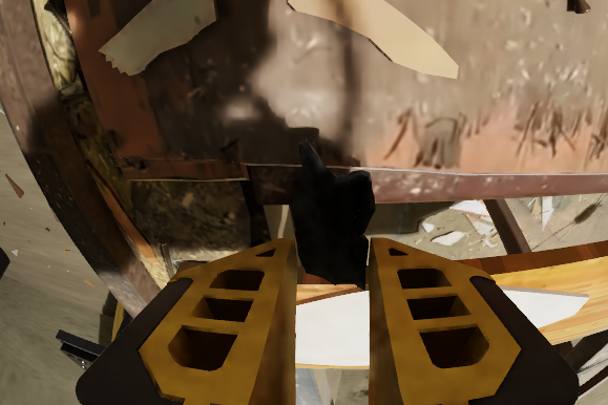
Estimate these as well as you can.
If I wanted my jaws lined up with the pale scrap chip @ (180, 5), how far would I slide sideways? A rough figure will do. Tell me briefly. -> Maybe 4 cm left.
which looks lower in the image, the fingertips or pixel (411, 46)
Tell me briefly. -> The fingertips are lower in the image.
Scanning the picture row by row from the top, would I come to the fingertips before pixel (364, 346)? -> Yes.
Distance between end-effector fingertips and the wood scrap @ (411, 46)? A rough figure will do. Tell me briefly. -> About 6 cm.
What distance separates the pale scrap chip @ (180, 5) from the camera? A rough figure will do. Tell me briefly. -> About 8 cm from the camera.
